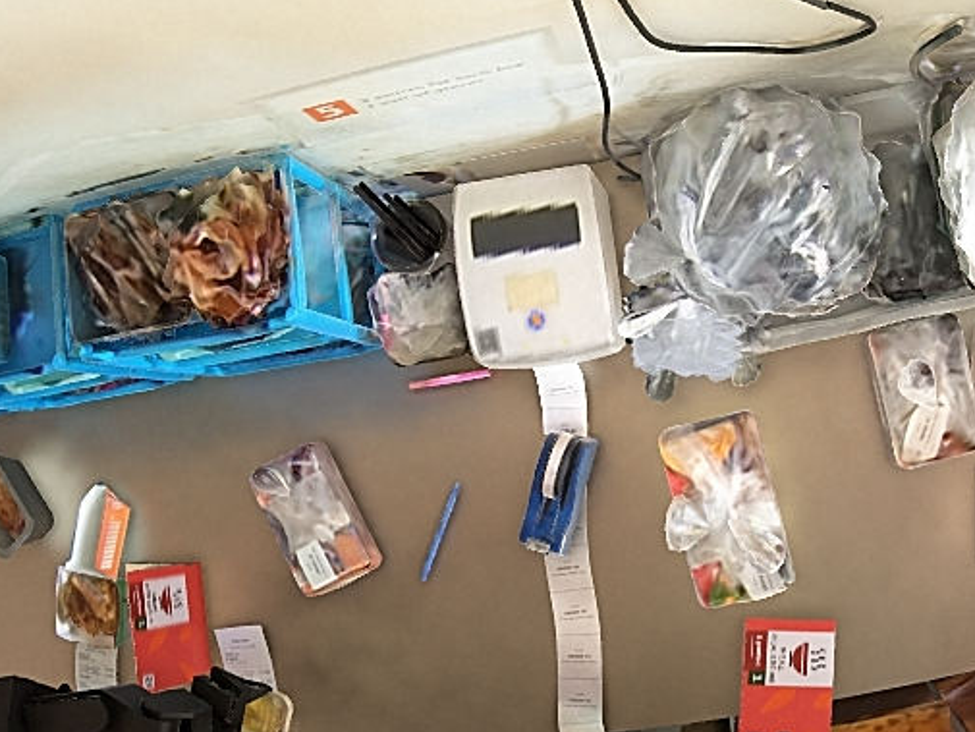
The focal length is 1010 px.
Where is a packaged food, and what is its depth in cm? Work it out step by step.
Position in the image: (916, 412)
Opposite edges: (909, 320), (942, 461)
Apparent size = √((942 − 909)² + (461 − 320)²) = 145 px
Physical size ≈ 17.2 cm
Depth = focal length × physical size / apparent size = 1010 × 17.2 / 145 = 119.8 cm
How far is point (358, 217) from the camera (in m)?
1.331
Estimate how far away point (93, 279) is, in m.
1.052
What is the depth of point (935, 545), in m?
1.189
